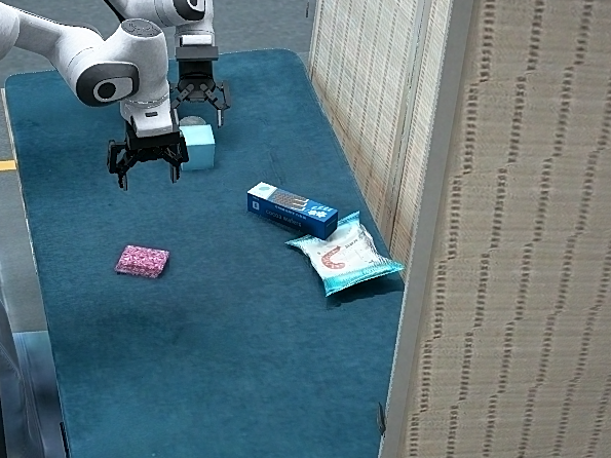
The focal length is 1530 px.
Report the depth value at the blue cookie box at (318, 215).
~10.2 feet
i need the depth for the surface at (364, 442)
~8.9 feet
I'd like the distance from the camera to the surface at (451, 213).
~7.7 feet
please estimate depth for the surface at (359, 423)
~9.0 feet
